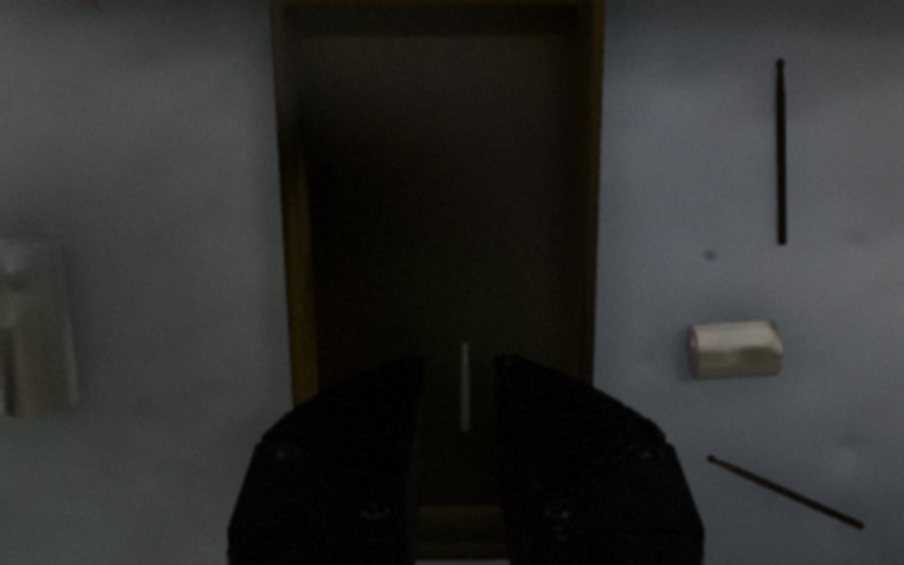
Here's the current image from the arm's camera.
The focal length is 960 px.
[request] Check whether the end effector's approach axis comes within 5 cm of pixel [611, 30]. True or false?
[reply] False.
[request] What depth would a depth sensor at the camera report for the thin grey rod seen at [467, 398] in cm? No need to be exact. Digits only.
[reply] 22
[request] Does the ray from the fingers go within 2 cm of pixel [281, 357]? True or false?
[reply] False.
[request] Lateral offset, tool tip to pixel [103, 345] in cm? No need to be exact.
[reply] left 8
